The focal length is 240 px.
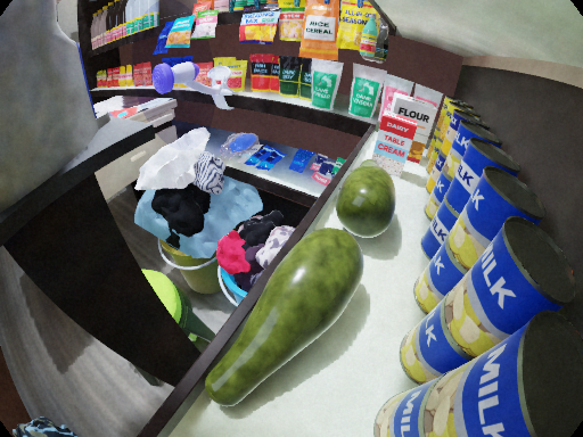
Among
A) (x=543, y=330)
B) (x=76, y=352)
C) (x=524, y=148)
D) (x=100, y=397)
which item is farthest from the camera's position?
(x=76, y=352)

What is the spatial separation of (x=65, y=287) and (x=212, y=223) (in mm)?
630

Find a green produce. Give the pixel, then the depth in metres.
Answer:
(257, 353), 0.157 metres

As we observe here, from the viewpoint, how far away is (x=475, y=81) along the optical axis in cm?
41.2

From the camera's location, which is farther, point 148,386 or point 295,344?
point 148,386

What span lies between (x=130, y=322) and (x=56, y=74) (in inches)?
12.32

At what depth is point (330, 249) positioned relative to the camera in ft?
0.651

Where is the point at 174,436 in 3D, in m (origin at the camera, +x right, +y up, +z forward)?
(-0.096, -0.180, 0.127)

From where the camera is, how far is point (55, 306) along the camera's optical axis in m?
0.815

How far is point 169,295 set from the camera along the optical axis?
729 mm

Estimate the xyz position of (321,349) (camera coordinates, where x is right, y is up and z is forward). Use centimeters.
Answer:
(2.8, -12.1, 20.1)

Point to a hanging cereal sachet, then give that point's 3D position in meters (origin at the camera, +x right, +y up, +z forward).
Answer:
(319,24), at (0.065, 0.453, 0.442)

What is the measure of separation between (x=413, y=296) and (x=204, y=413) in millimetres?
244

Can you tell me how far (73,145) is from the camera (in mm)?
117

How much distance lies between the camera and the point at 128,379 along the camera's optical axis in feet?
2.240

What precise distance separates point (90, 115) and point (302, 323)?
0.785 ft

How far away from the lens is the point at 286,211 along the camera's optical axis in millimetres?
1242

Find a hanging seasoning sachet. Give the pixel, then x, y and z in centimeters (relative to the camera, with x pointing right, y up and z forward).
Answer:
(349, 34), at (13.2, 42.2, 44.0)

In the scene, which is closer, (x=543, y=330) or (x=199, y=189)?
(x=543, y=330)

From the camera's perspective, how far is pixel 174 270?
1.128 m
